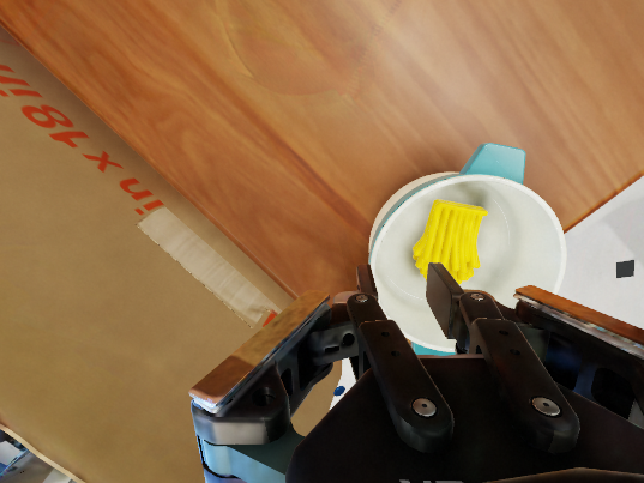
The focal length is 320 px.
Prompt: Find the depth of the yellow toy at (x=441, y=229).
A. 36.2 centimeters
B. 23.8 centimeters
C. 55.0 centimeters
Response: B

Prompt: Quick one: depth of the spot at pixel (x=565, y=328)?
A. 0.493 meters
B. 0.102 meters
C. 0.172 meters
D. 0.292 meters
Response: B

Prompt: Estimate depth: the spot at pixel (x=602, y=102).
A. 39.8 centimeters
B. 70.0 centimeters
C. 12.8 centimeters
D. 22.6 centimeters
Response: D

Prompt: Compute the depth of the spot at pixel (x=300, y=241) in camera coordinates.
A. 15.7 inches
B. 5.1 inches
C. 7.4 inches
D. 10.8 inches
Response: D

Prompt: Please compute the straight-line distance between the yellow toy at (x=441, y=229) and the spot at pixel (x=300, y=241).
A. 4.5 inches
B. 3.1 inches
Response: A

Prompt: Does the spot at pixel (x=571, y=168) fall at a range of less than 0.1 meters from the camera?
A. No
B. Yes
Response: A

